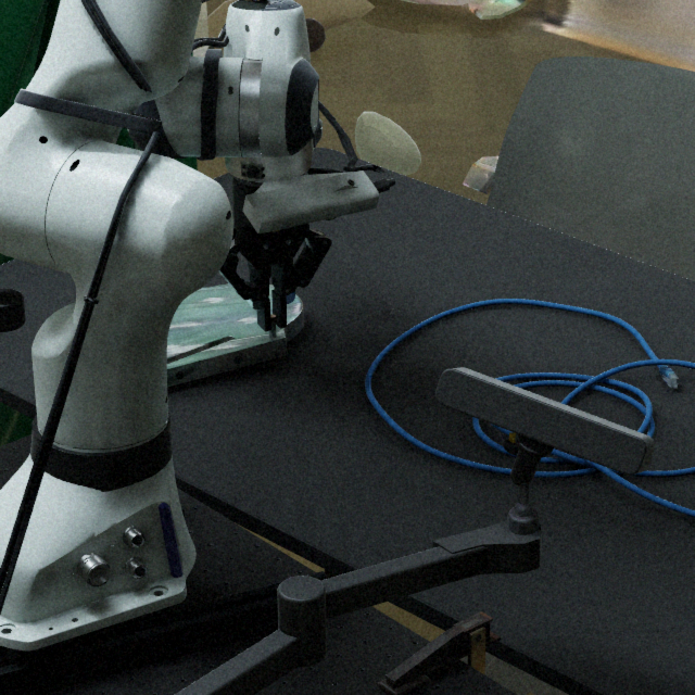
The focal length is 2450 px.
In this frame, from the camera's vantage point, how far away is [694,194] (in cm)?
311.7

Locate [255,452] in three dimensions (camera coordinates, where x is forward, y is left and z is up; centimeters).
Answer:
(242.5, 9.1, -10.4)

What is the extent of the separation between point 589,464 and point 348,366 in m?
0.326

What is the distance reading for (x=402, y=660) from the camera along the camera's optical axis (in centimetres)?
206.9

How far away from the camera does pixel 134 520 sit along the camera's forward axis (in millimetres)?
2038

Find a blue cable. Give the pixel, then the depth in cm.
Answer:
(666, 377), 253.0 cm

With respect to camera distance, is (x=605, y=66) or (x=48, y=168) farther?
(x=605, y=66)

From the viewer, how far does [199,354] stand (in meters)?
2.551

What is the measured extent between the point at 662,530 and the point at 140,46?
715 millimetres

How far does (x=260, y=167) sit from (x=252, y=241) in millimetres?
95

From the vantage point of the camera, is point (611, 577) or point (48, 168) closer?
point (48, 168)

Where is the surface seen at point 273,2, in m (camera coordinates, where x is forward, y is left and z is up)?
(2.431, 0.074, 0.342)

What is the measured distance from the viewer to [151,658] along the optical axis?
206.2 cm

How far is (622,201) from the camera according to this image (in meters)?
3.174

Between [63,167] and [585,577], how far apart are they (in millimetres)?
629

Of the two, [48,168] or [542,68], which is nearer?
[48,168]

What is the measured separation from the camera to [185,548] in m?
2.098

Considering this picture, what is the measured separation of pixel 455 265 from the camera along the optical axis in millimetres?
2800
